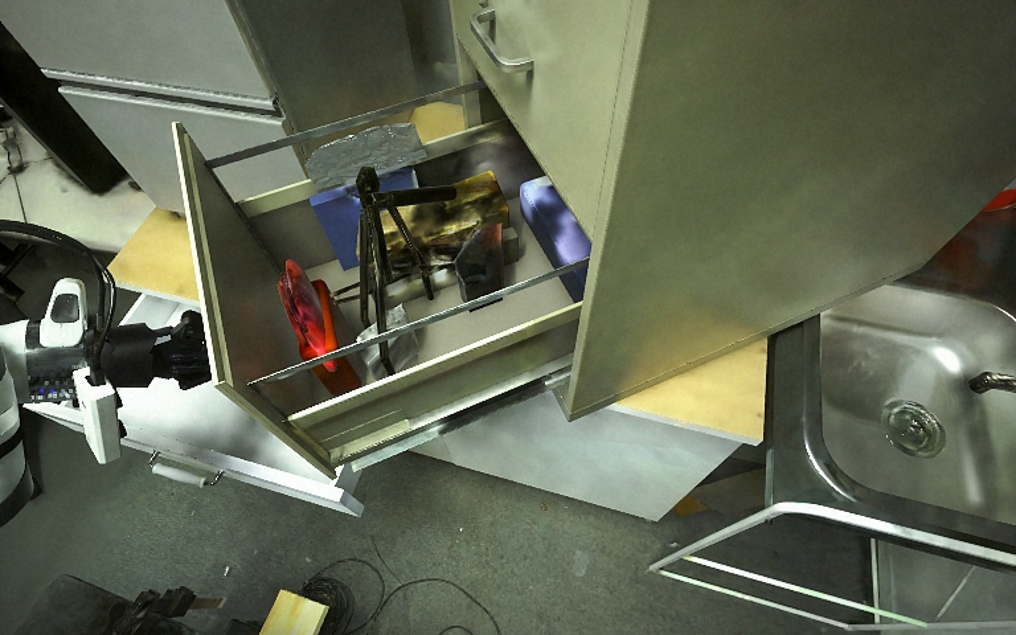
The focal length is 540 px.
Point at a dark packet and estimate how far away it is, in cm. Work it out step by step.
Position in the image: (475, 278)
Edges: (455, 264), (504, 262)
Size in pixels = sqrt((504 - 455)^2 + (264 - 262)^2) = 49 px
True size: about 6.8 cm
Depth = focal length * true size / size in pixels = 540 * 6.8 / 49 = 74.9 cm
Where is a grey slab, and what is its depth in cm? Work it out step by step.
Position in the image: (348, 163)
Edges: (307, 171), (419, 135)
Size in pixels = sqrt((419 - 307)^2 + (171 - 135)^2) = 118 px
True size: about 15.4 cm
Depth = focal length * true size / size in pixels = 540 * 15.4 / 118 = 70.5 cm
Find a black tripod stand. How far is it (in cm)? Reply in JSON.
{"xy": [371, 196], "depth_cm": 60.3}
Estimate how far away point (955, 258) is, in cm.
100.2
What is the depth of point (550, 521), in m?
1.623
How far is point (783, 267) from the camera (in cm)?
69.4
